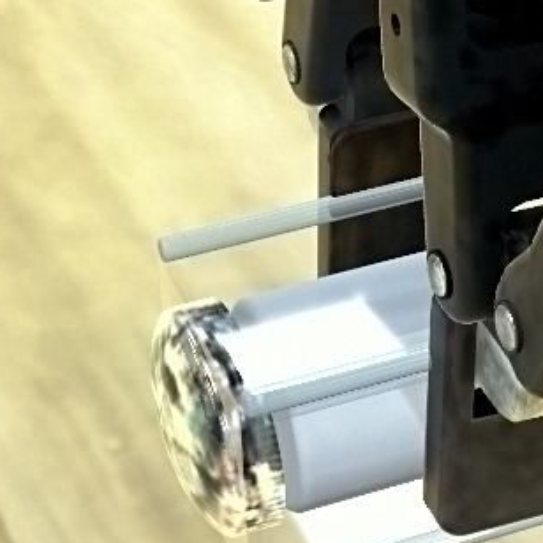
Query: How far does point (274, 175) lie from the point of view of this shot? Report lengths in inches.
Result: Approximately 16.0 in.
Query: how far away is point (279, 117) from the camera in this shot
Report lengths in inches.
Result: Approximately 16.7 in.
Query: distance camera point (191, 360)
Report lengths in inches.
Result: Approximately 9.5 in.
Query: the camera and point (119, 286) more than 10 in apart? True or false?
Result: True.
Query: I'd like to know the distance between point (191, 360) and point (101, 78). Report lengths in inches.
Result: Approximately 8.1 in.
